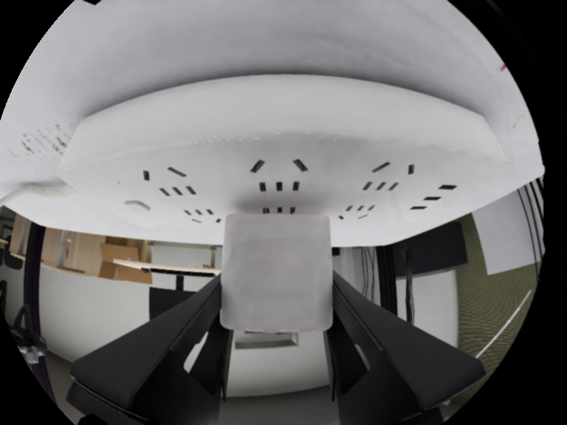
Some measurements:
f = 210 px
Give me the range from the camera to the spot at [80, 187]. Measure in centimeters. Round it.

~6 cm

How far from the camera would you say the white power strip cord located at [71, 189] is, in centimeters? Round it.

~9 cm

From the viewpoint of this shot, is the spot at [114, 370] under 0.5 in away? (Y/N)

N

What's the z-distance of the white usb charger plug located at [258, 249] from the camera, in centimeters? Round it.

~8 cm

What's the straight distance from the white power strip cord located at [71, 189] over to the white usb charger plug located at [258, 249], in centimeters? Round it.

~15 cm

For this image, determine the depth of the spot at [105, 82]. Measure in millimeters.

~47 mm

